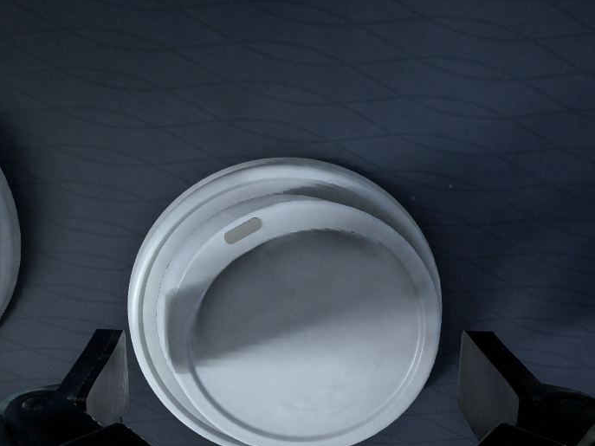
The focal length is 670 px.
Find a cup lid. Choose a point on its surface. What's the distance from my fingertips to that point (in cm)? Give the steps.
Where the fingertips would meet: pixel (292, 343), depth ≈ 18.4 cm
Cup lid: pixel (342, 365), depth ≈ 18.3 cm
Forward = object depth - fingertip depth = 18.3 - 18.4 = -0.1 cm
Right of the fingertips ≈ 1.4 cm
Down from the fingertips ≈ 0.6 cm
Straight-line distance = √(forward² + right² + down²) = √((-0.1)² + 1.4² + 0.6²) = 1.5 cm
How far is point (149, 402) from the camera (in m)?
0.205
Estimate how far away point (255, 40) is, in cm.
17.5
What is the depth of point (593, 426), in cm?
11.7
